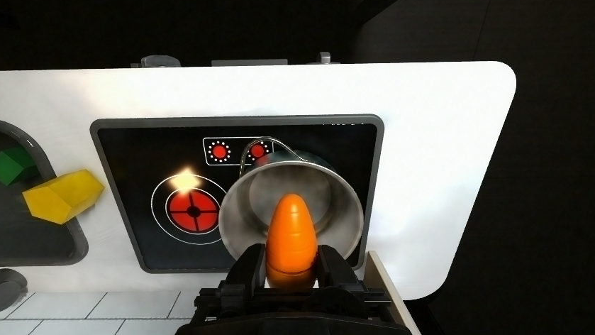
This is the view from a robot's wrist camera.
The sideways and vertical offset from the gripper's axis to the yellow block at [57, 206] is 8 inches left and 1 inch up.
The sideways and vertical offset from the gripper's axis to the faucet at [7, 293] is 13 inches left and 4 inches down.
The along-axis distance from the fingertips to the faucet works out to 4 inches.
